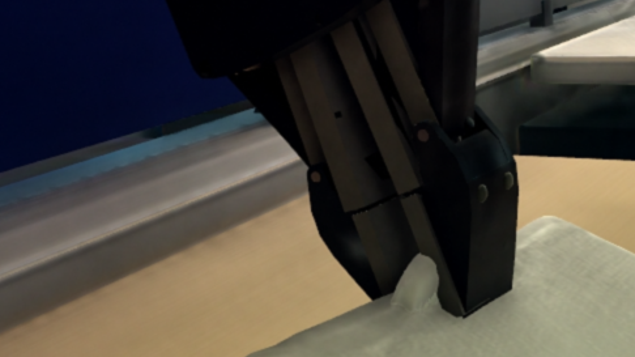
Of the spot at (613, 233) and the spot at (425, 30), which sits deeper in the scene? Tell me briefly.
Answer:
The spot at (613, 233).
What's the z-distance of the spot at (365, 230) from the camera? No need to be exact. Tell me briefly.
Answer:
Roughly 30 centimetres.
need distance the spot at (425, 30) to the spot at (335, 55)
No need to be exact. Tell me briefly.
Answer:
Estimated: 4 centimetres.
